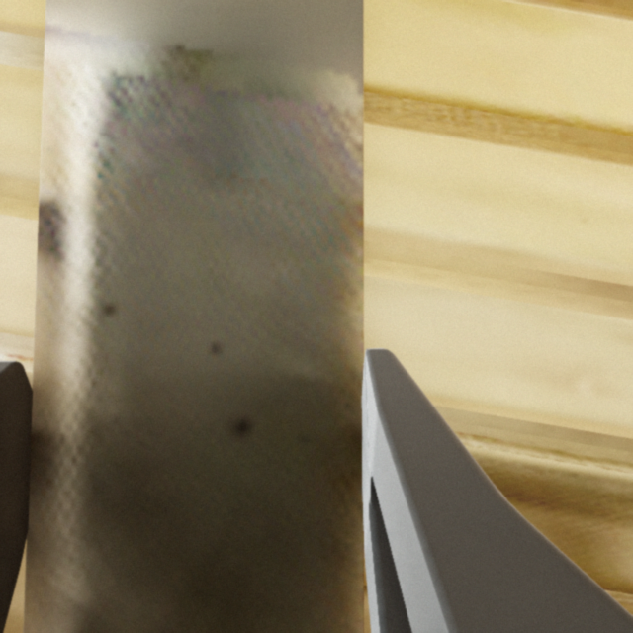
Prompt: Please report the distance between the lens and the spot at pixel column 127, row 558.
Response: ~0.084 metres

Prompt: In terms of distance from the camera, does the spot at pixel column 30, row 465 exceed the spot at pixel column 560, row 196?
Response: no

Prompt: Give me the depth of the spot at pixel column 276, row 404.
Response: ~0.086 metres

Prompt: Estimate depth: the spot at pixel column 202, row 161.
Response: ~0.088 metres

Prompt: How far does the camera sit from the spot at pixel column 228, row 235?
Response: ~0.087 metres

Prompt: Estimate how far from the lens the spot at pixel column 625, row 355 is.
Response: ~0.133 metres

